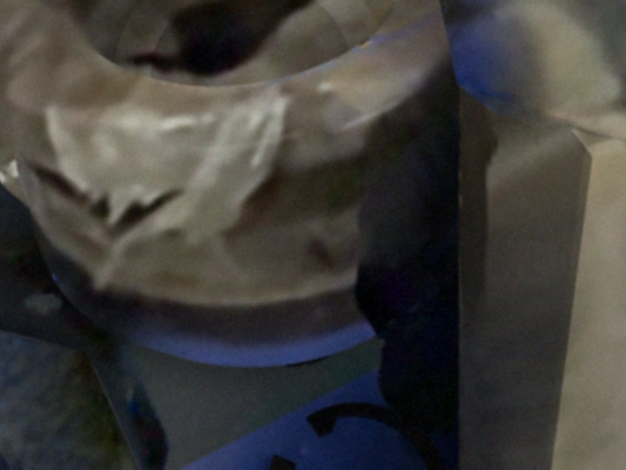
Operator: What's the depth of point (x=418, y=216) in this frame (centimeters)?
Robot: 20.2
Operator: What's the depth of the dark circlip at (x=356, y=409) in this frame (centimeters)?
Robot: 22.5
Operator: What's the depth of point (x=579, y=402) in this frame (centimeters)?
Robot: 14.5
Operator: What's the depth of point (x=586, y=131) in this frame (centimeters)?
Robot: 11.0
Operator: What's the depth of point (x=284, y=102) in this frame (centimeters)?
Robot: 17.1
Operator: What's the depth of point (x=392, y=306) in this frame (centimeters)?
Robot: 22.4
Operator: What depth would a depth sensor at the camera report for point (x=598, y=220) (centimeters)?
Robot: 11.6
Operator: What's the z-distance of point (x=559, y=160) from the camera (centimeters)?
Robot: 11.6
